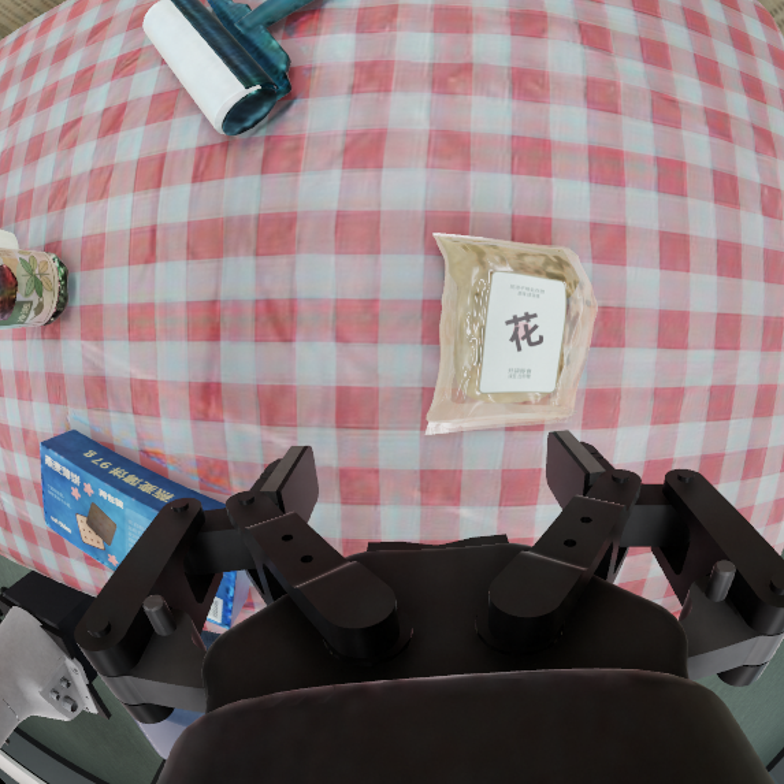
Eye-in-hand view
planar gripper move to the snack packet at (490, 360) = 3.6 centimeters right / 1.9 centimeters up
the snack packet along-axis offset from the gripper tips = 8.7 centimeters
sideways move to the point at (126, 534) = 24.1 centimeters left
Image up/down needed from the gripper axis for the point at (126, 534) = down
